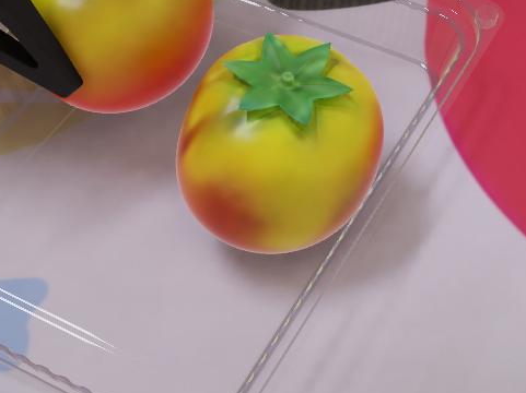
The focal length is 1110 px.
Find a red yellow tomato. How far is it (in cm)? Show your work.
Location: (290, 175)
Opposite edges: (253, 252), (307, 37)
Apparent size = √((307 - 253)² + (252 - 37)²) = 222 px
Physical size ≈ 7.4 cm
Depth = focal length · physical size / apparent size = 1110 · 7.4 / 222 = 37.0 cm
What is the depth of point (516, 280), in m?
0.37
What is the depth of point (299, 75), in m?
0.36
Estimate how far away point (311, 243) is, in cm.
36.7
